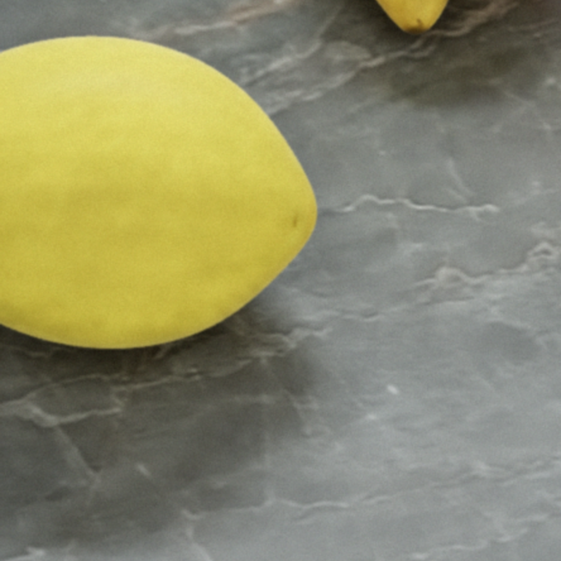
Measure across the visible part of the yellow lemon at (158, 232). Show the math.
True size ≈ 6.3 cm
Edge pixels: (158, 45), (158, 343)
Size in the image = 343 - 45 = 298 px
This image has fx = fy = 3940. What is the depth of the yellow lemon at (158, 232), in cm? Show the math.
Depth = focal length · true size / size in the image = 3940 · 6.3 / 298 = 83.3 cm
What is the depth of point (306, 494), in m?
0.842
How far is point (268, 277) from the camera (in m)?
0.846
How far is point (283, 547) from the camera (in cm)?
83.3
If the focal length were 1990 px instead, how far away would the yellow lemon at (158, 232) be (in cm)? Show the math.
Depth = focal length · true size / size in the image = 1990 · 6.3 / 298 = 42.1 cm
